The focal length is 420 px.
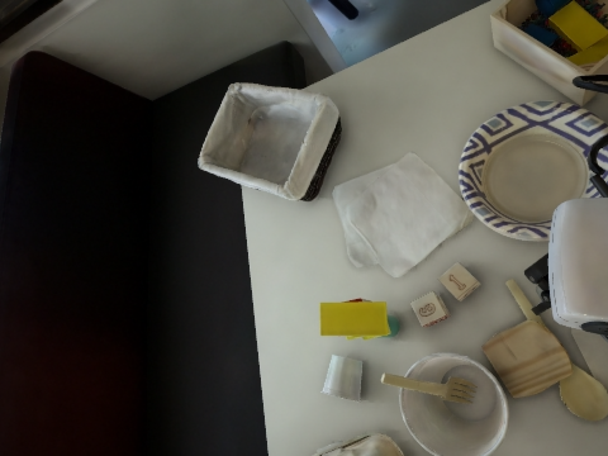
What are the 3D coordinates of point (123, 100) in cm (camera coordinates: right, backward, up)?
(-51.1, -115.5, 35.9)

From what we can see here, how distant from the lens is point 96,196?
3.326 feet

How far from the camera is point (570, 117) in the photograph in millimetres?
450

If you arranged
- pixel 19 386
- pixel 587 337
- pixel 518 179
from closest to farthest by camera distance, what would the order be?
pixel 587 337 < pixel 518 179 < pixel 19 386

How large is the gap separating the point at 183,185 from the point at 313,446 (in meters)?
0.77

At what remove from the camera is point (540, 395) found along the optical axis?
1.435 feet

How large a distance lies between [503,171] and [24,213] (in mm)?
908

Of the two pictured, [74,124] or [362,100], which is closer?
[362,100]

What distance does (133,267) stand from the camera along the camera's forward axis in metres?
1.05

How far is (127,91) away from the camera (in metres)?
1.18

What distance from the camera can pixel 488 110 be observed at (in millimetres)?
527

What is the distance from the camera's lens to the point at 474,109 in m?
0.54

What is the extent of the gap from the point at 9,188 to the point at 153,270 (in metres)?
0.37

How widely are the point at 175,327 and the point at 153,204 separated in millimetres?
351

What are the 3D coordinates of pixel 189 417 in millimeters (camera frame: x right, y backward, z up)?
(-258, -925, -424)

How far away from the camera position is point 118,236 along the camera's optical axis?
103.8 cm

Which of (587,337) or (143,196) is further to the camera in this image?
(143,196)

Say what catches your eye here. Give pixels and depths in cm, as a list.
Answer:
- basket (245, 143): 67.5 cm
- white napkins (400, 224): 54.1 cm
- letter block (459, 279): 46.8 cm
- white napkin (341, 191): 59.2 cm
- yellow roof block (335, 314): 37.6 cm
